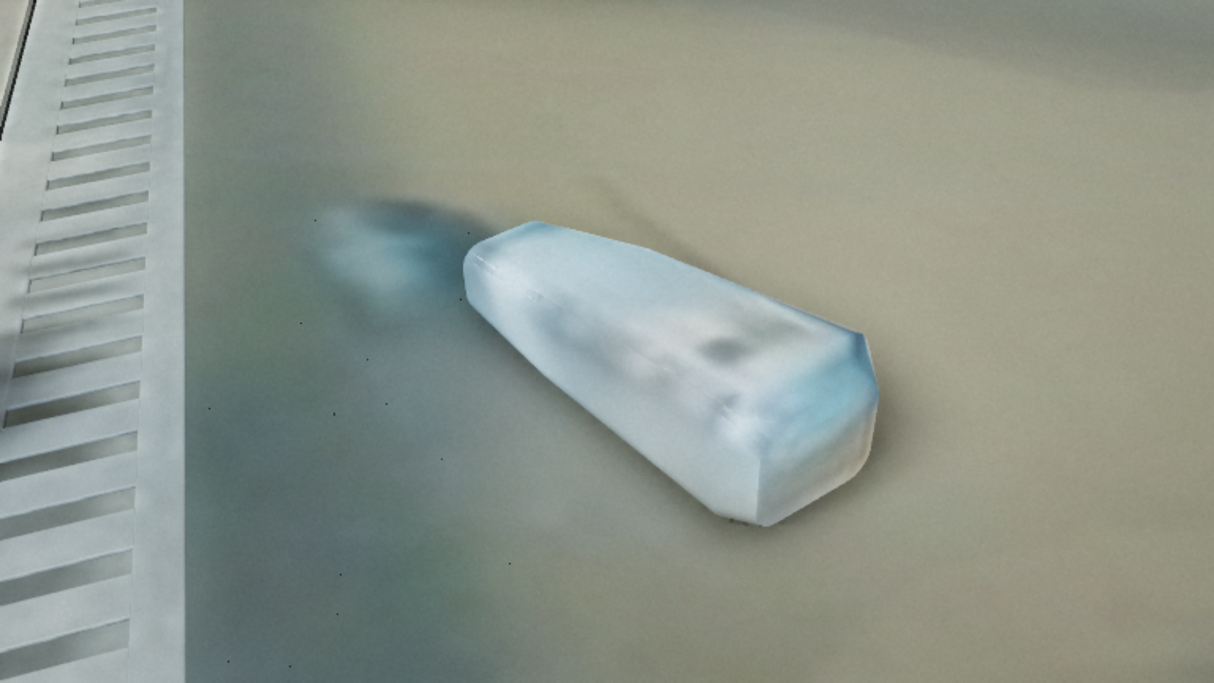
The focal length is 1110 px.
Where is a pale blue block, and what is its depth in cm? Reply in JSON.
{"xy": [740, 446], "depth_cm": 13.3}
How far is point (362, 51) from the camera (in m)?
0.258
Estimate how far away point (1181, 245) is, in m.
0.184
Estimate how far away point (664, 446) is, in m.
0.144
